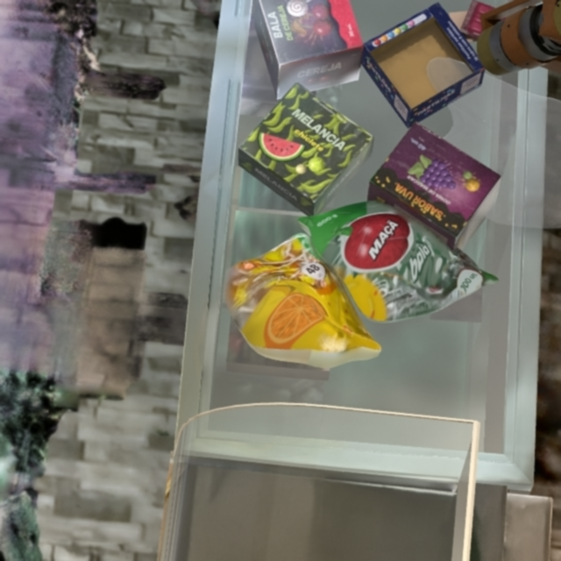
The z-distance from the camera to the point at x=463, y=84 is 2.92 m.
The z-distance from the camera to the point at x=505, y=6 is 2.55 m.
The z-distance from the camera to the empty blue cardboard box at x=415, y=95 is 2.95 m.
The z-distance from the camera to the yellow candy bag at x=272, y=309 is 2.75 m.
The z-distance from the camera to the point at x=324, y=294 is 2.78 m.
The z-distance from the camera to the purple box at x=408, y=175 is 2.81 m.
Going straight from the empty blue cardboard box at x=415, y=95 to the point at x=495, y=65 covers 0.40 m.
